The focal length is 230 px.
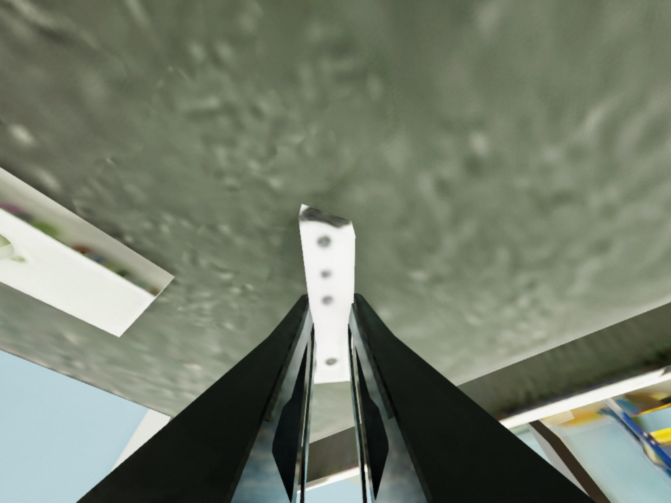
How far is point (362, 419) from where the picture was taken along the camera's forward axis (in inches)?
3.07

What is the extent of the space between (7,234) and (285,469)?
0.414 ft

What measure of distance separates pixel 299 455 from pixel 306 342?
34 millimetres

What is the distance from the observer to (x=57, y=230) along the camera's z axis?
0.09m

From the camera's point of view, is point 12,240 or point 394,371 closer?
point 394,371

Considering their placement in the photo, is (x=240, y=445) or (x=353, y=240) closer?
(x=240, y=445)

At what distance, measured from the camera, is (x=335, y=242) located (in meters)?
0.07

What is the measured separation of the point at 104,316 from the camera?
4.13 inches

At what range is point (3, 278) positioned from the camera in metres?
0.09

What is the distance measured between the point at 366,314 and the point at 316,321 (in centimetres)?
2.3

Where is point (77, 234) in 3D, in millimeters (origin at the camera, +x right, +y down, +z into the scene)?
(-102, -7, 90)

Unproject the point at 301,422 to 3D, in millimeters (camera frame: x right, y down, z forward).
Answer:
(-11, 55, 75)

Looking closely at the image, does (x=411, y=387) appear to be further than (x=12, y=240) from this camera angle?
No

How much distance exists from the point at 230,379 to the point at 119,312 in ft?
0.31

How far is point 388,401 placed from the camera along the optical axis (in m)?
0.04

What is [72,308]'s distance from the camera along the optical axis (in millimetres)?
102

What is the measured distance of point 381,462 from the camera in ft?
0.22
